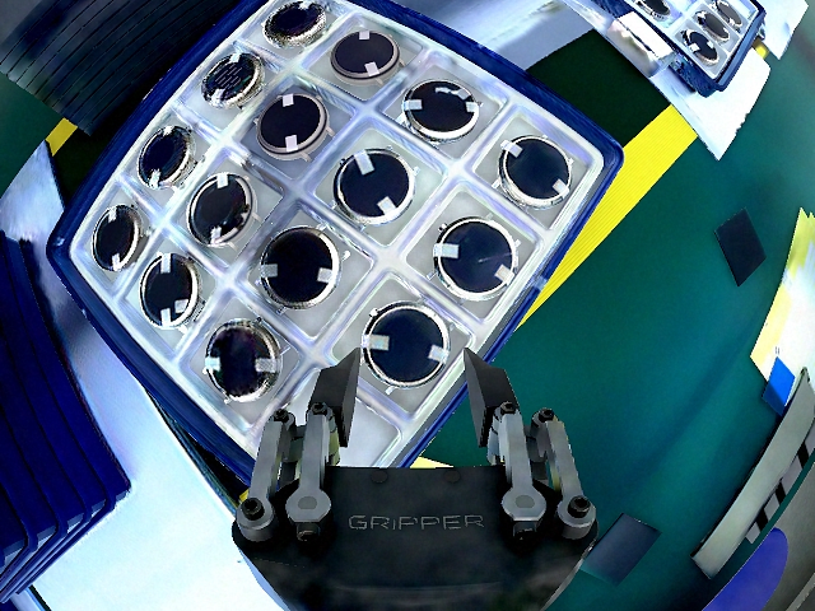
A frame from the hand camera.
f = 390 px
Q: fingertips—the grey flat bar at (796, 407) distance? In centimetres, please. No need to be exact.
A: approx. 38 cm
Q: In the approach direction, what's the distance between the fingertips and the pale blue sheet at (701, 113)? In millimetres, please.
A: approx. 147 mm
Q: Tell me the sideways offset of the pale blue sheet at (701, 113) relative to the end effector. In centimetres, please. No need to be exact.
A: right: 28 cm
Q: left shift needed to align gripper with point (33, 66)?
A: yep
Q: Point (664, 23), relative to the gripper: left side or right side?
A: right
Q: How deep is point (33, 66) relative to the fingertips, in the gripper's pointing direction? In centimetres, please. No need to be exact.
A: approx. 5 cm
